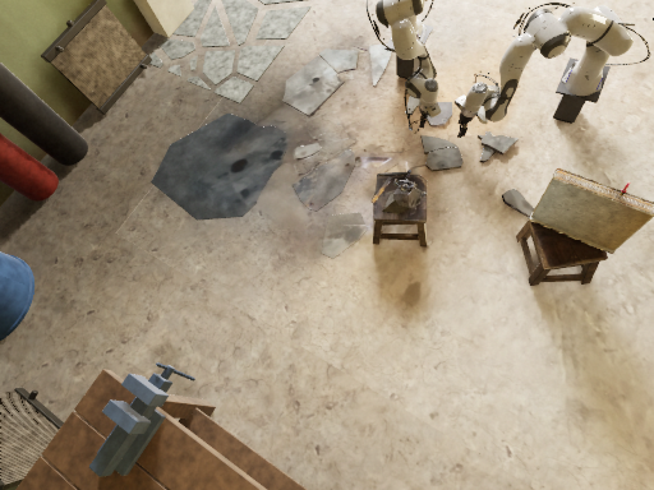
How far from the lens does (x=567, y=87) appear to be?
2241 mm

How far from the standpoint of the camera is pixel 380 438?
6.618ft

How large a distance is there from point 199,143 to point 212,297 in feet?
3.456

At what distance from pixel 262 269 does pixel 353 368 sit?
726mm

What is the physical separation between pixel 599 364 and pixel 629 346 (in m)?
0.160

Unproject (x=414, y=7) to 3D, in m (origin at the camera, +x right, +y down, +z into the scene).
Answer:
(0.384, -1.045, 1.936)

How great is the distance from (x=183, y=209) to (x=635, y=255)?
244.0 cm

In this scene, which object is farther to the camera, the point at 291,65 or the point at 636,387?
the point at 291,65

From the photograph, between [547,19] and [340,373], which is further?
[340,373]

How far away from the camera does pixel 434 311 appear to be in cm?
219.7

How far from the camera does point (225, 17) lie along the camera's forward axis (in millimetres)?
3264

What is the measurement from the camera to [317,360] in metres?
2.196

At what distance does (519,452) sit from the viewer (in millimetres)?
1910

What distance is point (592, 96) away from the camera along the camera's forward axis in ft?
7.250

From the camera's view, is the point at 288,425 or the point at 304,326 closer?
the point at 288,425

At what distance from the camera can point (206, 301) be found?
2412 millimetres

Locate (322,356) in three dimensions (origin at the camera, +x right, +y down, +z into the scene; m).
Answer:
(-0.022, 0.557, 2.200)

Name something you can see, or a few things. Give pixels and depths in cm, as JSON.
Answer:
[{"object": "large grey slab", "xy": [318, 88], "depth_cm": 285.2}, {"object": "small wooden stool", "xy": [551, 255], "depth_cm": 195.4}]
